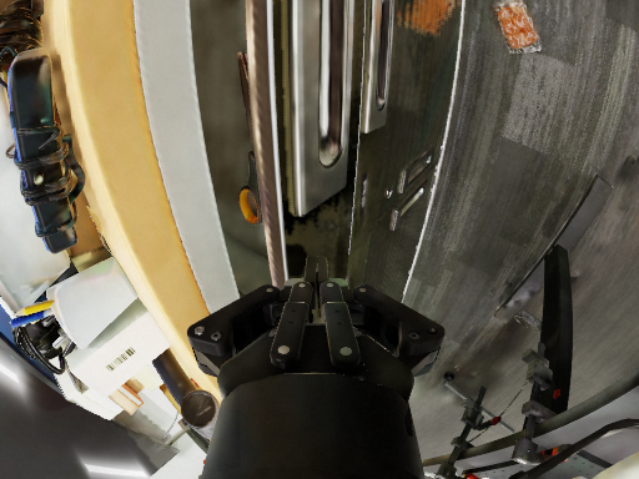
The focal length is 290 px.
[request] Please compare the white container located at (100, 303) and the orange packet located at (521, 25) and say which is nearer to the camera.
[reply] The white container
[request] Pixel (504, 398) and pixel (337, 167): which of them is farther from the lens?
[reply] Pixel (504, 398)
[request] When you look at this picture and think about how far things are from the camera, which would you say is nearer, pixel (121, 160) or pixel (184, 130)?
[reply] Pixel (121, 160)
[request] Can you tell how far pixel (508, 348) is from the camera?
[reply] Approximately 110.1 cm
[request] Where along the depth axis is pixel (598, 155), counting from the camera?
[reply] Approximately 54.9 cm
